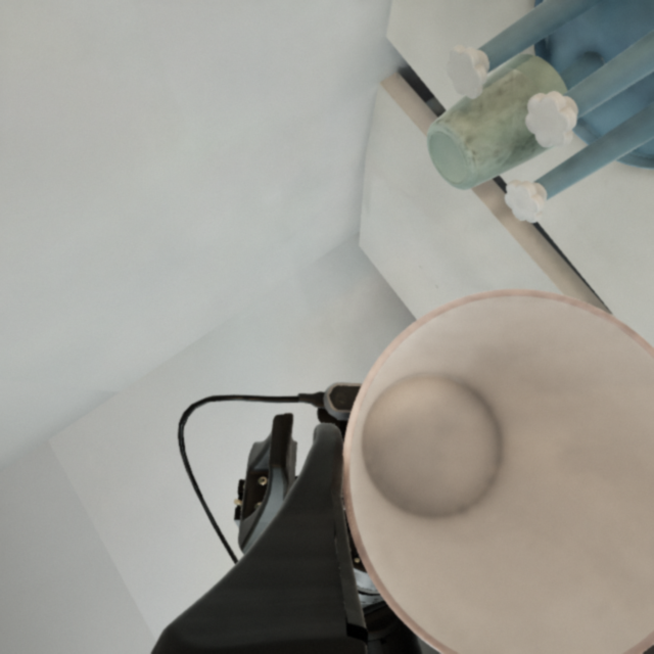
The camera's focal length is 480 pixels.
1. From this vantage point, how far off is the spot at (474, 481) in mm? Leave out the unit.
173
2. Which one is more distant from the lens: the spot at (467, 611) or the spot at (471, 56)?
spot at (471, 56)
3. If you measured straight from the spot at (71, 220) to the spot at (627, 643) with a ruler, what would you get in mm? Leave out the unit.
577
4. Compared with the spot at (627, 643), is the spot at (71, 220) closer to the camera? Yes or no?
No.
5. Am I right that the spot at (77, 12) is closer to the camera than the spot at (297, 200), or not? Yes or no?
Yes.
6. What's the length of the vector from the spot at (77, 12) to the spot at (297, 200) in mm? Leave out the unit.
532
